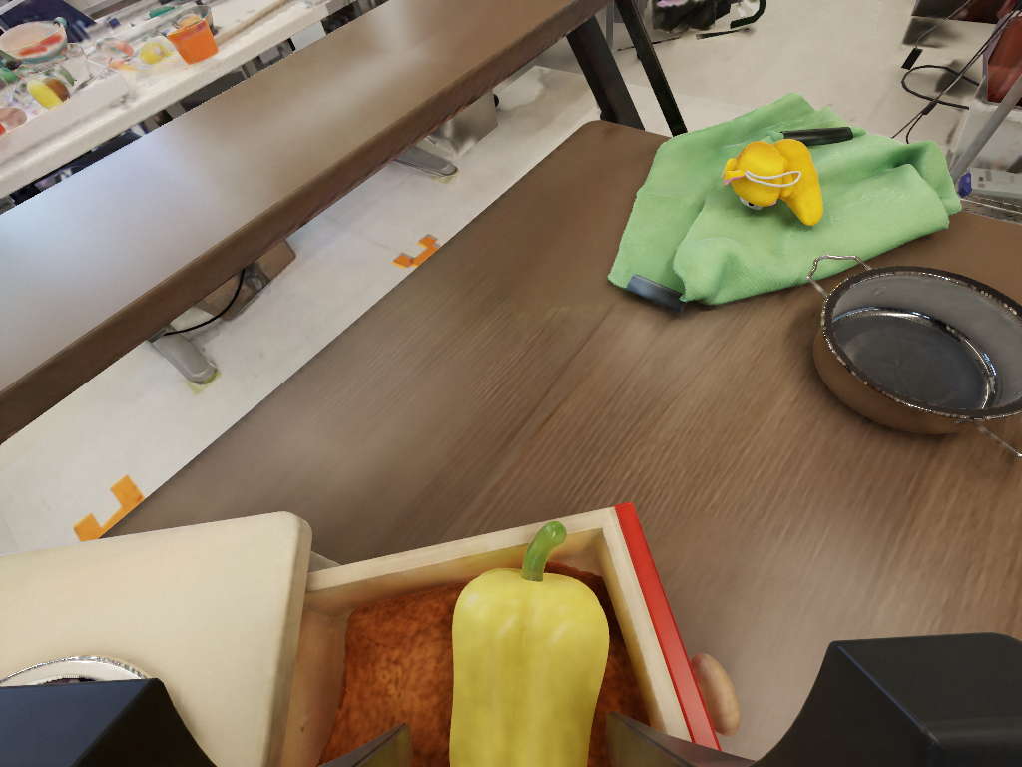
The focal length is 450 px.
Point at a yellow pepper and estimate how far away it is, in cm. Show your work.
Pixel: (502, 629)
Endpoints: (453, 642), (608, 646)
Size in pixels = sqrt((608 - 453)^2 + (646 - 642)^2) = 155 px
Real size: about 4.2 cm
Depth = focal length * real size / size in pixels = 450 * 4.2 / 155 = 12.2 cm
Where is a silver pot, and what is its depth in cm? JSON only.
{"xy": [899, 339], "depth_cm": 26.4}
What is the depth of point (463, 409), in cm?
28.3
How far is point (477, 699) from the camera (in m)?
0.117
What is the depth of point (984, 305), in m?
0.241
